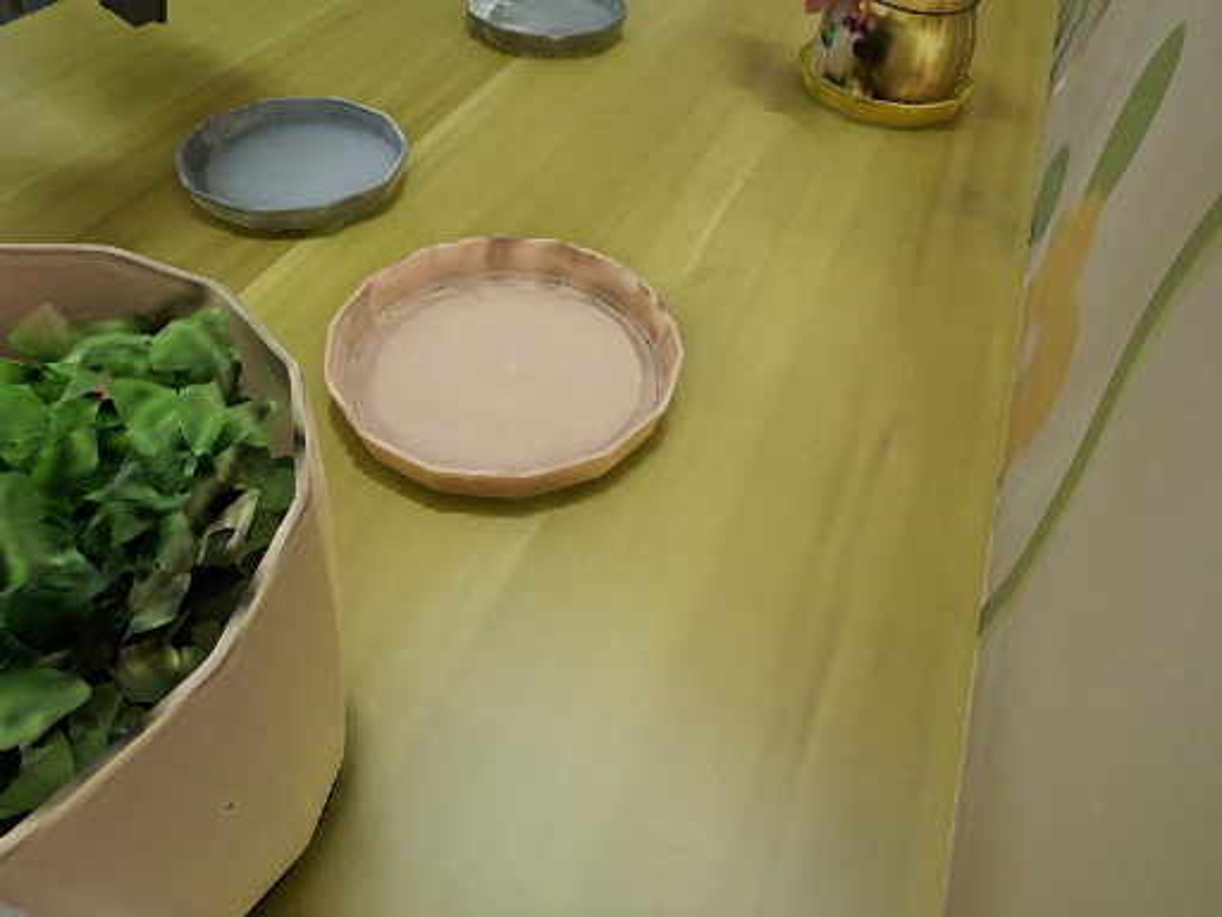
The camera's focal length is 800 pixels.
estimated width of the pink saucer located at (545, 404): 5.4 inches.
